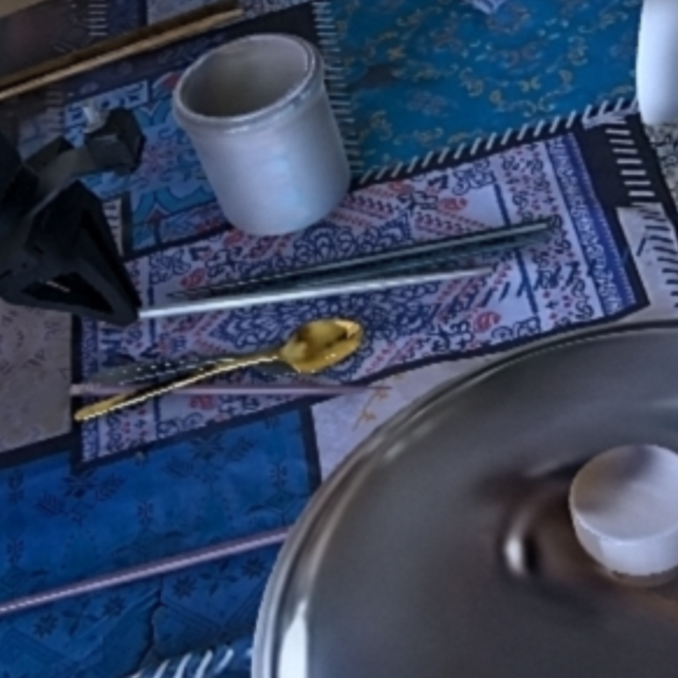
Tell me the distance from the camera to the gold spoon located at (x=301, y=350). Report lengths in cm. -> Roughly 102.5 centimetres.
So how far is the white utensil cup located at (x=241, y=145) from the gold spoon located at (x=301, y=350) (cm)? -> Roughly 13.5 centimetres.
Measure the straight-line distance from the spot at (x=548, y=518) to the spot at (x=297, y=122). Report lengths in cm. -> Roughly 58.3 centimetres.
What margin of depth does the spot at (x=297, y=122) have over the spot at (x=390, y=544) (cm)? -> Roughly 52.7 centimetres.
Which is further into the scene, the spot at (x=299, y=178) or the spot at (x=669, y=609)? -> The spot at (x=299, y=178).
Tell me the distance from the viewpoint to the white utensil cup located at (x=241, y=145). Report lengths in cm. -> Roughly 106.8 centimetres.
